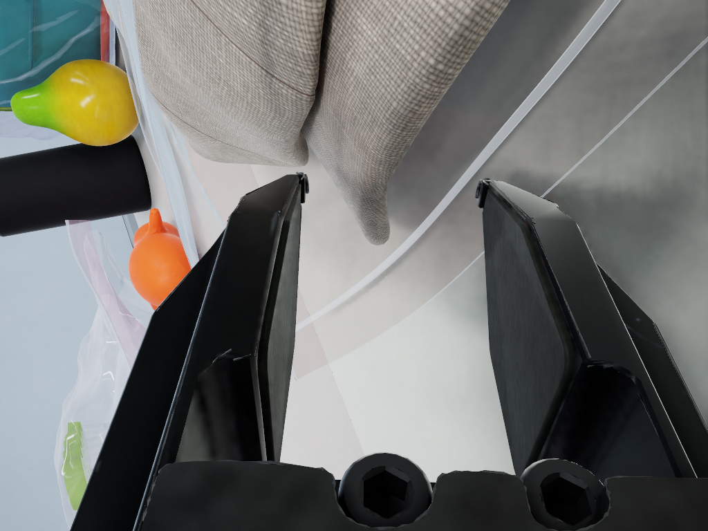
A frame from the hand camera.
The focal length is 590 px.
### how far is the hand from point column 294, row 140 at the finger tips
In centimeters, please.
3.2

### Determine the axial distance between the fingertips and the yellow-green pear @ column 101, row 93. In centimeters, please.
30.8

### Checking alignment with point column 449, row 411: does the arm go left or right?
right

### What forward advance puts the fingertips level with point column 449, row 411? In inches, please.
0.3

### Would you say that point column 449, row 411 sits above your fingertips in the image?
no

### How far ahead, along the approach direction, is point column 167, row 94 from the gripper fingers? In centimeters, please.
3.7

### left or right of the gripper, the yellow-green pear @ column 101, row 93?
left

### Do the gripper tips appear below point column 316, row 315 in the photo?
no

